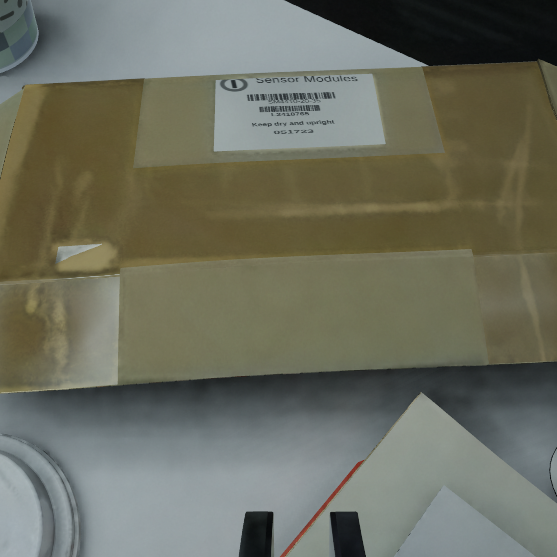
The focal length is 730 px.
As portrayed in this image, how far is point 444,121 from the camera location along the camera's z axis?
0.322 metres

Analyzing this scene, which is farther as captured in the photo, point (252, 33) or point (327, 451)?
point (252, 33)

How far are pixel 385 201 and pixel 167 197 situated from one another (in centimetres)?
9.0

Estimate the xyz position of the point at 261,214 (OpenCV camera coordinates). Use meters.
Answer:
(-0.007, -0.026, 0.294)

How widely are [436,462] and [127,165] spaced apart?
175 millimetres

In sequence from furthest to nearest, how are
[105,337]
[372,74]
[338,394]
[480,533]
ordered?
[372,74] > [338,394] > [105,337] > [480,533]

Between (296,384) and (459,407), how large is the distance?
0.236ft

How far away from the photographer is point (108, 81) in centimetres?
34.8

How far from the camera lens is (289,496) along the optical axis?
304 millimetres

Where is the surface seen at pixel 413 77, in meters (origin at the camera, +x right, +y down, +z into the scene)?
(0.065, -0.096, 0.343)

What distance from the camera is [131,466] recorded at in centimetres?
31.1

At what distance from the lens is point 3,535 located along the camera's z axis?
282 millimetres

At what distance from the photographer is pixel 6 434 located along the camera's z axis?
316 mm

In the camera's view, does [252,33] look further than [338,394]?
Yes

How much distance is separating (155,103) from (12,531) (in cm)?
19.1

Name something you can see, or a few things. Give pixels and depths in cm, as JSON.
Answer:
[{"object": "brown cardboard box", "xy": [402, 235], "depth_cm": 28.5}]

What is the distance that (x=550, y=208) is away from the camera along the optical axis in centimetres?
28.9

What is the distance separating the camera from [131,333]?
10.80 inches
